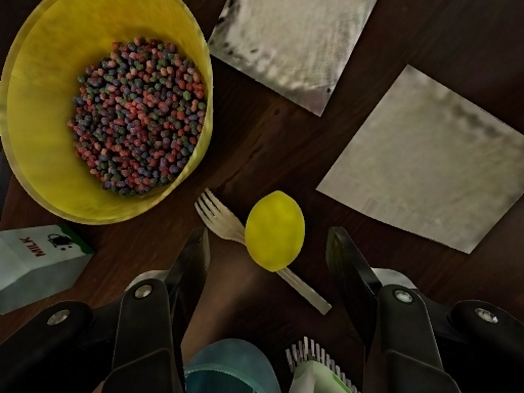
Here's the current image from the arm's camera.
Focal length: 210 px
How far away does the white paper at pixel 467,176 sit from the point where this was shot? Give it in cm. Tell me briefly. 15.8 cm from the camera.
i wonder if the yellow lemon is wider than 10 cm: No
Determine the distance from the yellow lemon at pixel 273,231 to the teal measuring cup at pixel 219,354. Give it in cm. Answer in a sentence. I get 10.1 cm.
